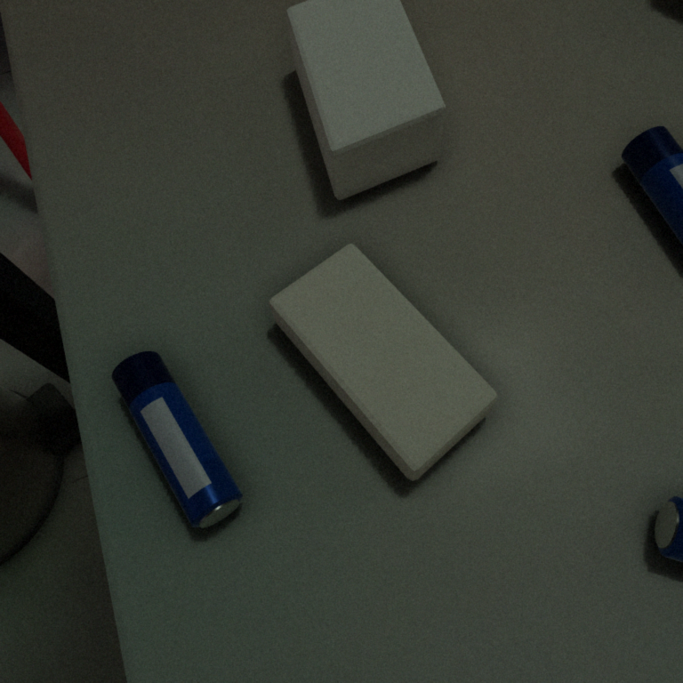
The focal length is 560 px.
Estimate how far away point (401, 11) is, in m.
0.183
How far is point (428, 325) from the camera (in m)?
0.148
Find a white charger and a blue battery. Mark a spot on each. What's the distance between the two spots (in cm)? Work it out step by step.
White charger: at (357, 69), depth ≈ 17.4 cm
Blue battery: at (162, 395), depth ≈ 14.6 cm
Gap in the image plane ≈ 11.2 cm
Depth gap = 17.4 - 14.6 = 2.8 cm
Distance = √(gap in the image plane² + depth gap²) = √(11.2² + 2.8²) = 11.5 cm
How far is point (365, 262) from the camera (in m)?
0.157
